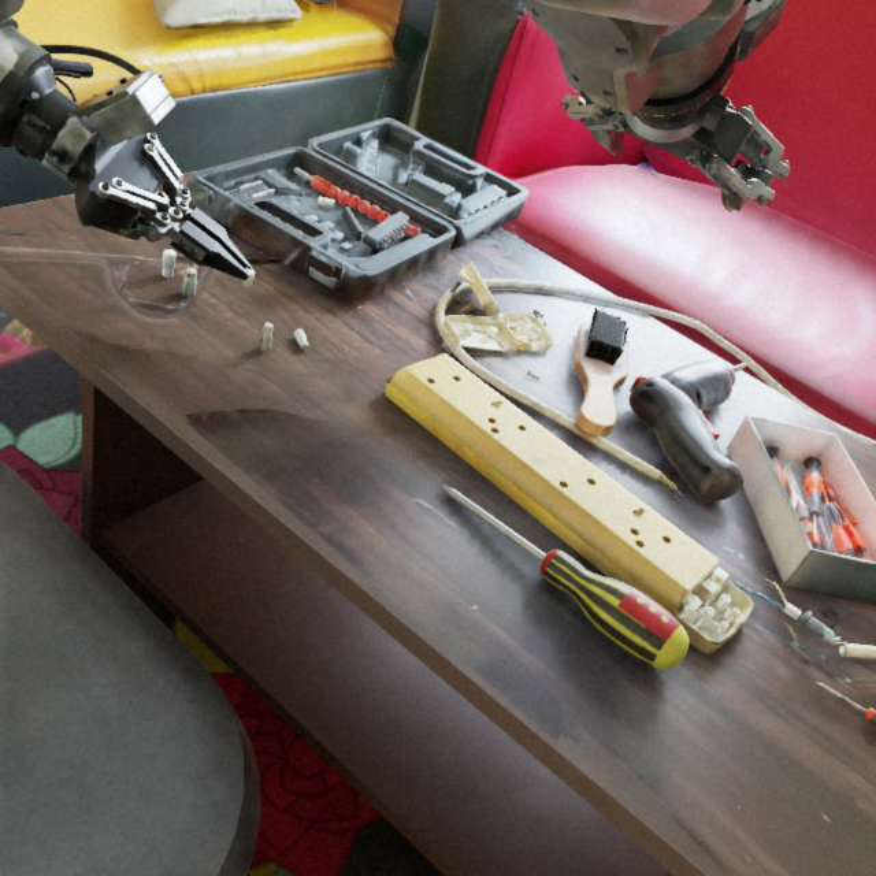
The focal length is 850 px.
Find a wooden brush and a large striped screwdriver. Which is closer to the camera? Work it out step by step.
Wooden brush: at (594, 340), depth: about 75.1 cm
Large striped screwdriver: at (646, 622), depth: about 50.4 cm
Depths: 50.4 < 75.1
Answer: large striped screwdriver
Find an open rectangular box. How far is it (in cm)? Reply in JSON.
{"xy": [774, 515], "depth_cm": 64.5}
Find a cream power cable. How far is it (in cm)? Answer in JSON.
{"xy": [628, 456], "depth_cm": 67.2}
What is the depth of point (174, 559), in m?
0.880
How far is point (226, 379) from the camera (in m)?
0.624
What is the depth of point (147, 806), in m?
0.575
